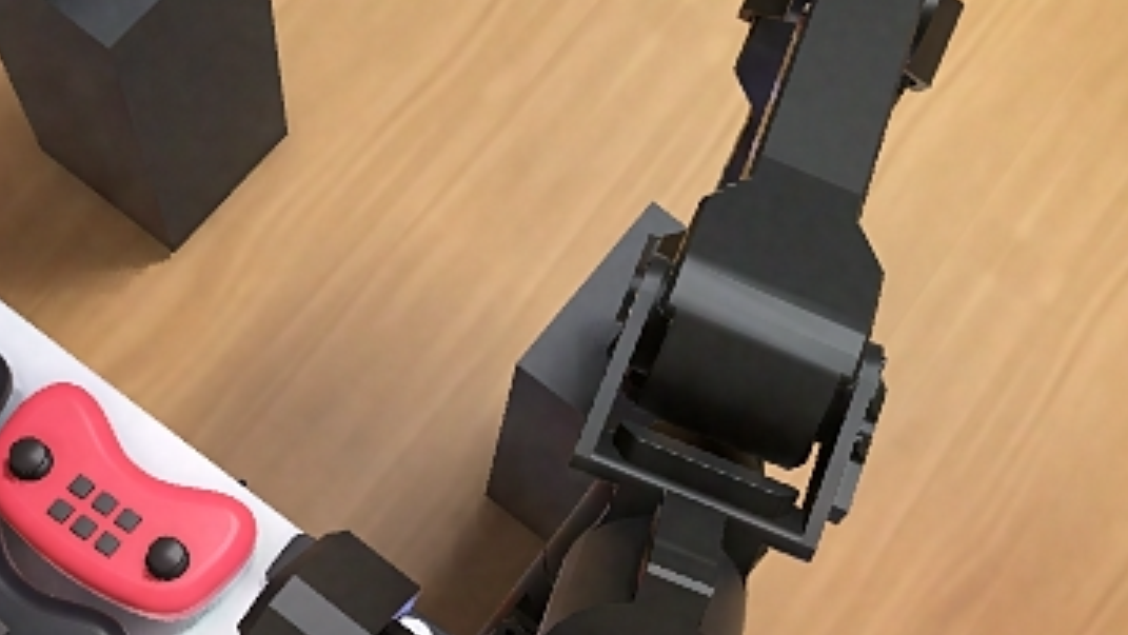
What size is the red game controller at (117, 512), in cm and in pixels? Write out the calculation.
Real size ≈ 15.3 cm
Edge pixels: (0, 428), (224, 589)
Size in pixels = √((224 − 0)² + (589 − 428)²) = 276 px
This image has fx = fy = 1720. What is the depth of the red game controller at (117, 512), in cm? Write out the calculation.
Depth = focal length × real size / size in pixels = 1720 × 15.3 / 276 = 95.3 cm
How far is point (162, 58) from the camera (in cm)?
113.7
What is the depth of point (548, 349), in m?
1.05
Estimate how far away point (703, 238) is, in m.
0.51
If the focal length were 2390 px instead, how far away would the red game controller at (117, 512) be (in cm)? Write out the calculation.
Depth = focal length × real size / size in pixels = 2390 × 15.3 / 276 = 132.5 cm
